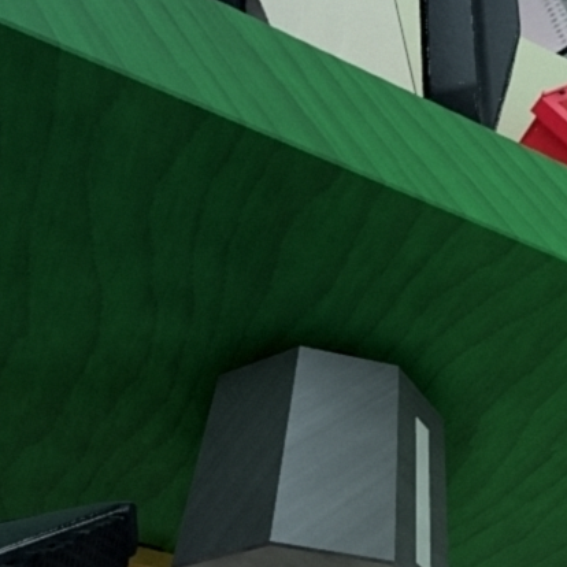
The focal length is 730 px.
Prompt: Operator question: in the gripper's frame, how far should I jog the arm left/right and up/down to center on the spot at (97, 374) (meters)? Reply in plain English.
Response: Shift 0.033 metres left and 0.011 metres up.

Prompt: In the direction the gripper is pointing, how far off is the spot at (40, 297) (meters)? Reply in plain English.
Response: Approx. 0.008 metres.

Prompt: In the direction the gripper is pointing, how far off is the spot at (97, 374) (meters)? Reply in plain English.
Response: Approx. 0.015 metres.

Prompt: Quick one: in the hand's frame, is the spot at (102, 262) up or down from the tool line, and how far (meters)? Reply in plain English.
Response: Move 0.027 metres up.

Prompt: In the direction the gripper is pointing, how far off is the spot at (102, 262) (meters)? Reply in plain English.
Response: Approx. 0.005 metres.

